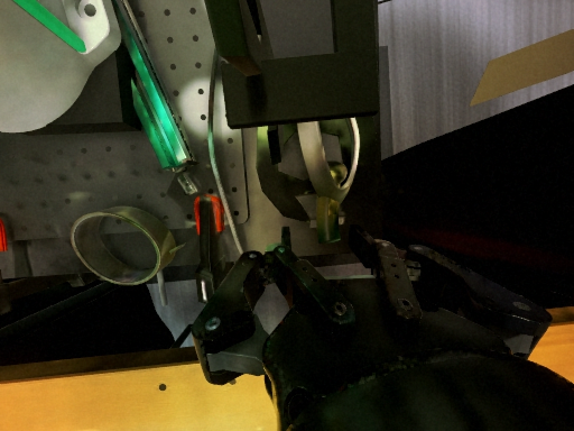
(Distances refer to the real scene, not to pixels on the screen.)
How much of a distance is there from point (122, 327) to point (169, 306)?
272 mm

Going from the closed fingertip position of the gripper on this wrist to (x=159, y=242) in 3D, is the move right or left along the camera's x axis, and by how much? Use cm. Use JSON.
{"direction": "left", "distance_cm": 15.5}

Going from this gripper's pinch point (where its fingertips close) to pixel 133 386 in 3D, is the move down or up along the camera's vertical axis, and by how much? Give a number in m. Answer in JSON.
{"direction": "down", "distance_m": 0.178}

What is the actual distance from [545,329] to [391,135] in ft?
3.909

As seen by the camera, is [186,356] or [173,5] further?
[186,356]

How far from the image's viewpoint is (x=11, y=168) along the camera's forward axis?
0.613ft

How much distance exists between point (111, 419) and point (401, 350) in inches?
13.44

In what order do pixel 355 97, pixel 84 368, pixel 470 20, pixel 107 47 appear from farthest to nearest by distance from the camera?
1. pixel 470 20
2. pixel 84 368
3. pixel 107 47
4. pixel 355 97

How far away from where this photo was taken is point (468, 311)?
0.078 m

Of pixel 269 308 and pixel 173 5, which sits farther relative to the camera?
pixel 269 308

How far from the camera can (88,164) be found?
187mm

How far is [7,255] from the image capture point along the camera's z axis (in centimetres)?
20.7

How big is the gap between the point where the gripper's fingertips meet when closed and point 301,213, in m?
0.039

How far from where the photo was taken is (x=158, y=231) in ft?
0.589

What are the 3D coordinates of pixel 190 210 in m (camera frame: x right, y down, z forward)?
(-0.104, -0.005, 0.192)

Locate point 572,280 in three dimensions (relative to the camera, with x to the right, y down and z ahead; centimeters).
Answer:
(53.7, 12.1, 33.6)

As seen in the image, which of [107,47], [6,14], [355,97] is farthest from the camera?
[107,47]

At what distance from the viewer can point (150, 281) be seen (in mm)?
1076

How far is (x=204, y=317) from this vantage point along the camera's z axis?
2.78 inches

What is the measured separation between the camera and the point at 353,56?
0.061 m

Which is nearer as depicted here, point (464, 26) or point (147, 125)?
point (147, 125)

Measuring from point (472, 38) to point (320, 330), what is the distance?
5.599 feet

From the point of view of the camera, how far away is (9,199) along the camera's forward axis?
0.620 feet

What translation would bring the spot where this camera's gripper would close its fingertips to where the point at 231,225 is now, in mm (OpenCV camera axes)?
(-86, -7, 12)

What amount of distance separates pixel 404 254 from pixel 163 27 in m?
0.298

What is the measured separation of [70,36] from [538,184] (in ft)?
2.264

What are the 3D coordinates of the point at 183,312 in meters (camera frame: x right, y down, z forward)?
(-0.635, 0.594, 1.094)
